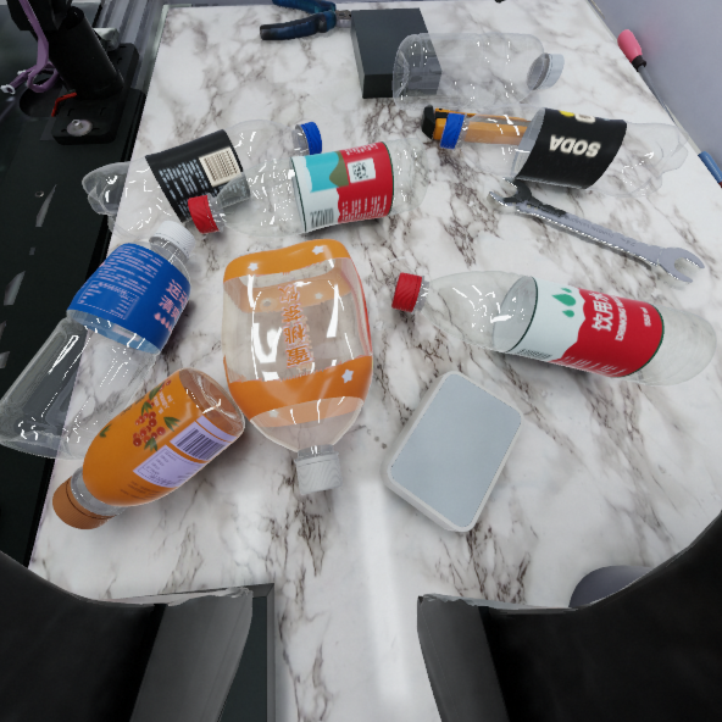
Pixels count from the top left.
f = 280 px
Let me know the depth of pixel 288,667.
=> Roughly 0.170 meters.
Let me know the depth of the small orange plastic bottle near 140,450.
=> Roughly 0.154 meters.
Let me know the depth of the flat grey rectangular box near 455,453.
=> Roughly 0.213 meters.
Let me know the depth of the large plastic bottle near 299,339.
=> Roughly 0.200 meters.
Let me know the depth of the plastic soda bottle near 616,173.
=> Roughly 0.329 meters.
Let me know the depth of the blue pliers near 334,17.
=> Roughly 0.459 meters.
